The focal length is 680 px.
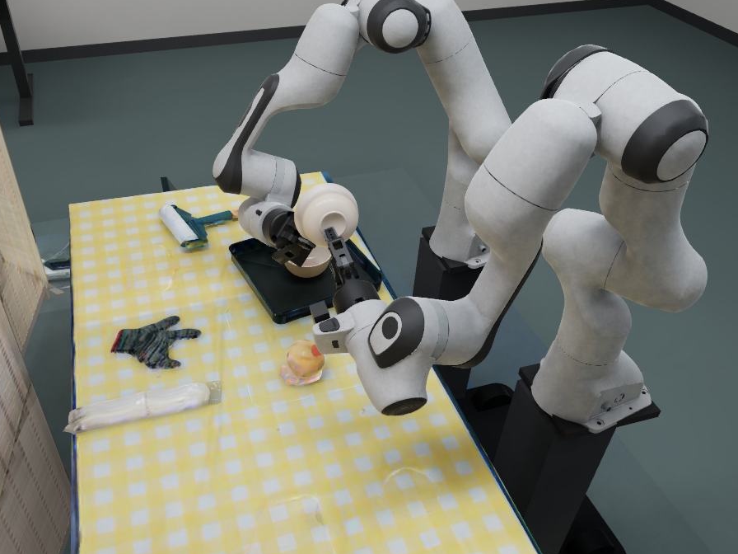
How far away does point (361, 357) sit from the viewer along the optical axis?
3.333 feet

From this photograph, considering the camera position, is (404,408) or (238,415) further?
(238,415)

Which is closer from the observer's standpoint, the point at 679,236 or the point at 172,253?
the point at 679,236

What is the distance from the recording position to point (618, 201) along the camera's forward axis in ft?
3.233

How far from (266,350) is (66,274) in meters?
1.542

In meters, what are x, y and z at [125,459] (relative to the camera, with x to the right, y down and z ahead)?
(-0.425, 0.319, 1.159)

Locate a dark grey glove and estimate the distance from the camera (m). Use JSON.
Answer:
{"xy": [147, 345], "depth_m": 1.350}

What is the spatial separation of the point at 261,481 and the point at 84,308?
601mm

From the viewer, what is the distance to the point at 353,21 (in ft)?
4.122

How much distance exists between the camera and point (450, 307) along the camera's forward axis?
99.0 cm

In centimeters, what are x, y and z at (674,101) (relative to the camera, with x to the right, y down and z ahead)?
(34.5, -19.8, 78.8)

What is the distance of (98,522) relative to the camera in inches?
41.92

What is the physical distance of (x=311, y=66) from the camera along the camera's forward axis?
49.83 inches

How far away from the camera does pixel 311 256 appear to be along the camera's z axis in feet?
5.293

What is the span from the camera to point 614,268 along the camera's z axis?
1080 mm

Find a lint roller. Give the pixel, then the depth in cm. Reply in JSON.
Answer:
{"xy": [184, 232], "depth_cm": 161.2}

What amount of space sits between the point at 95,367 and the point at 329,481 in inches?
20.90

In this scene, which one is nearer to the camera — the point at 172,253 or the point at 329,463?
the point at 329,463

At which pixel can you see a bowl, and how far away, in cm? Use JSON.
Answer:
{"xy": [320, 208], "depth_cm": 115.6}

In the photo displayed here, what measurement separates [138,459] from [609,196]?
2.888 feet
